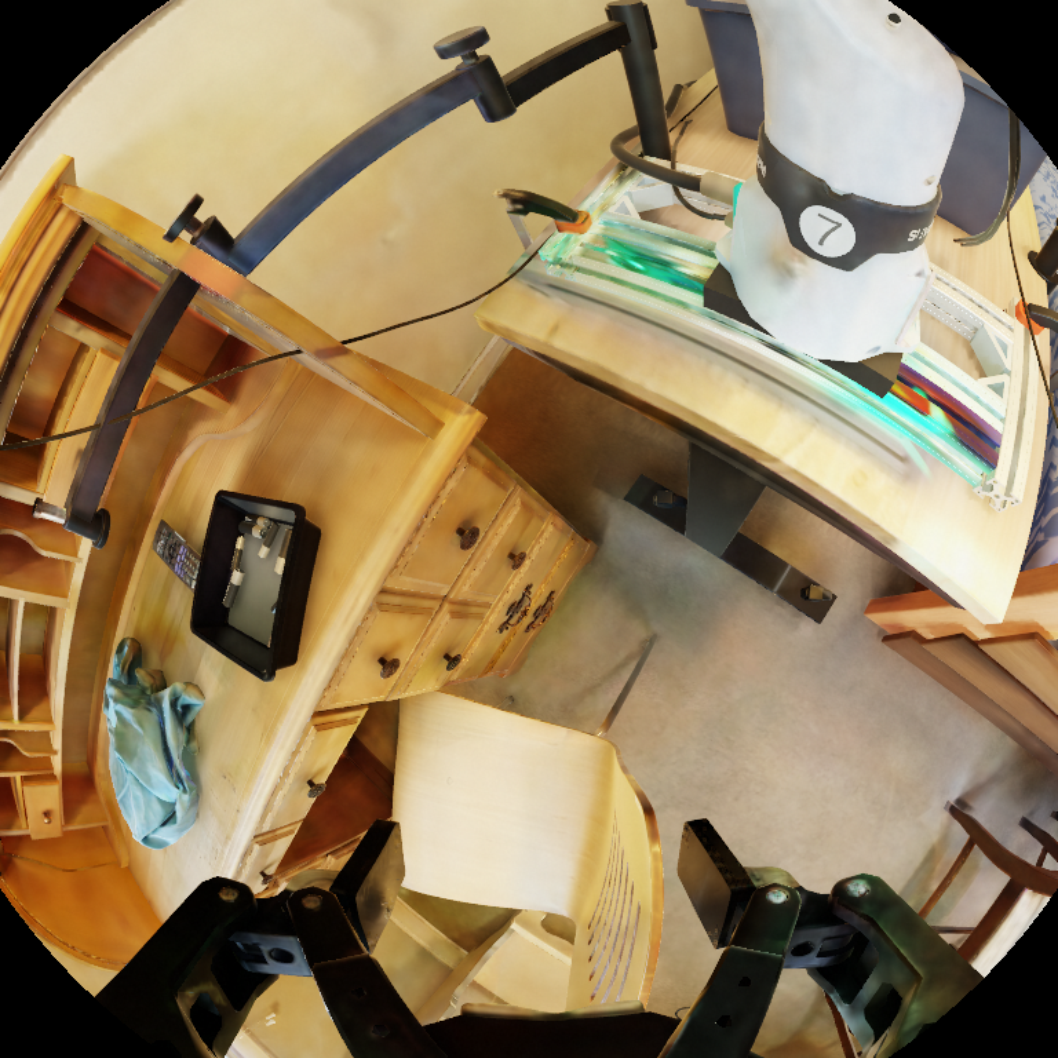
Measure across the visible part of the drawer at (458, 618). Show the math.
Actual size ≈ 34.6 cm
Edges: (410, 695), (534, 499)
Apparent size = sqrt((534 - 410)^2 + (695 - 499)^2) = 232 px
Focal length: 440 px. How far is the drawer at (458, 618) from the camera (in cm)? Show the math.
Distance from the camera = focal length * actual size / apparent size = 440 * 34.6 / 232 = 65.6 cm
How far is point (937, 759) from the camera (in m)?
0.690
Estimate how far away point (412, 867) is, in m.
0.641
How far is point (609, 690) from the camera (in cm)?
103.6
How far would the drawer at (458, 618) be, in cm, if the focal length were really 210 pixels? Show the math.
Distance from the camera = focal length * actual size / apparent size = 210 * 34.6 / 232 = 31.3 cm
